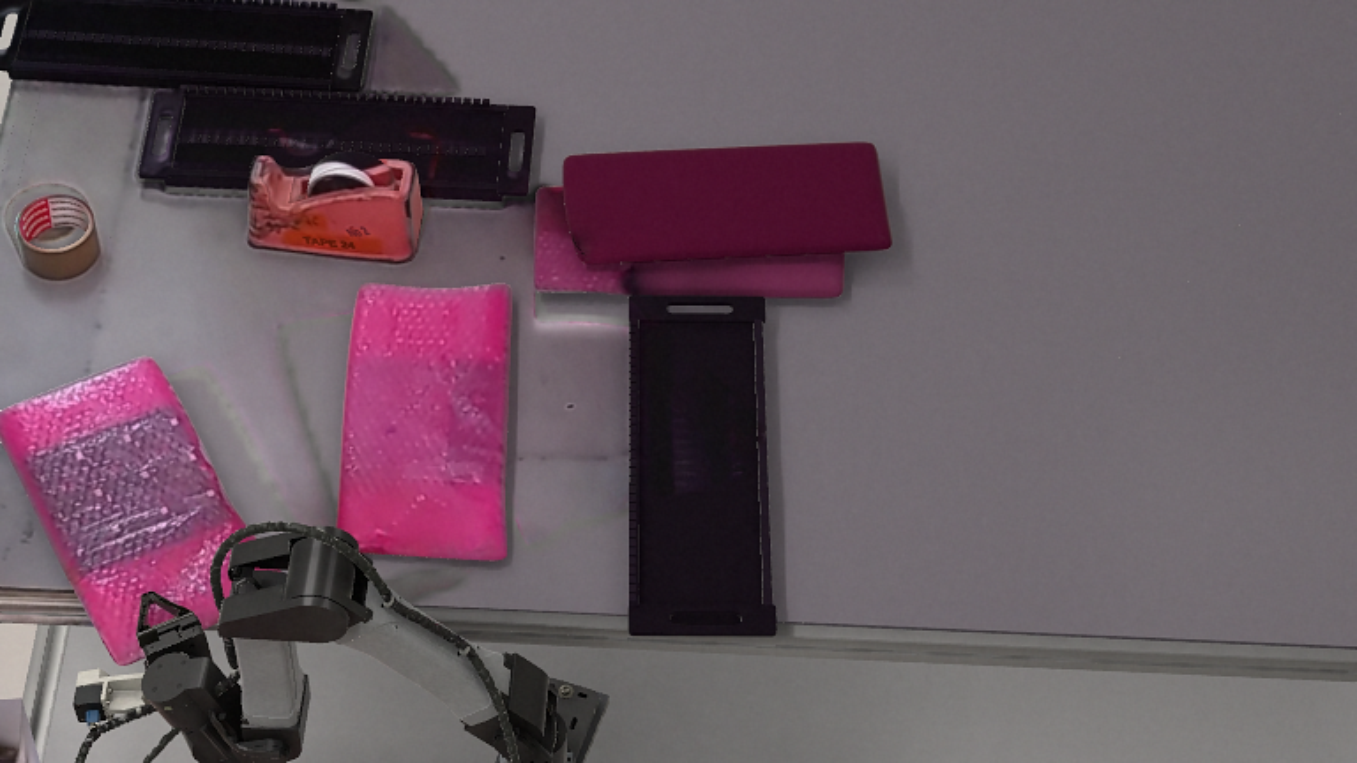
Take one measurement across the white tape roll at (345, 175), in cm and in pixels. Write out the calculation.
True span ~ 8.8 cm
Opposite edges: (311, 175), (388, 168)
Apparent span = sqrt((388 - 311)**2 + (175 - 168)**2) = 77 px
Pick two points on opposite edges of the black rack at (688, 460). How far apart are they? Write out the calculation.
True span ~ 15.2 cm
Opposite edges: (629, 466), (768, 466)
Apparent span = 768 - 629 = 139 px
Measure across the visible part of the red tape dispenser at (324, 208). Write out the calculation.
True span ~ 20.3 cm
Opposite edges: (247, 206), (423, 211)
Apparent span = sqrt((423 - 247)**2 + (211 - 206)**2) = 176 px
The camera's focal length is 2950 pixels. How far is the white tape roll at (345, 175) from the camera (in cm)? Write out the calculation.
Distance = focal length * true span / apparent span = 2950 * 8.8 / 77 = 337.1 cm
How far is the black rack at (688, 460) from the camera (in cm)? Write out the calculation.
Distance = focal length * true span / apparent span = 2950 * 15.2 / 139 = 322.6 cm
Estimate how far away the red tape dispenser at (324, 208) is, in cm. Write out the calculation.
Distance = focal length * true span / apparent span = 2950 * 20.3 / 176 = 340.3 cm
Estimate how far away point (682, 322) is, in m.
3.340
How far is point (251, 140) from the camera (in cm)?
350.8
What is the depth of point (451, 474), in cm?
319.2
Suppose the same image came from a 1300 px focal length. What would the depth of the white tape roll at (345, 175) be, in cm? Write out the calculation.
Distance = focal length * true span / apparent span = 1300 * 8.8 / 77 = 148.6 cm
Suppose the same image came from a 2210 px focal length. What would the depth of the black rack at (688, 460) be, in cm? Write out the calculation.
Distance = focal length * true span / apparent span = 2210 * 15.2 / 139 = 241.7 cm
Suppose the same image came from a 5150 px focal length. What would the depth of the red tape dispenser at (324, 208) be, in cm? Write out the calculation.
Distance = focal length * true span / apparent span = 5150 * 20.3 / 176 = 594.0 cm
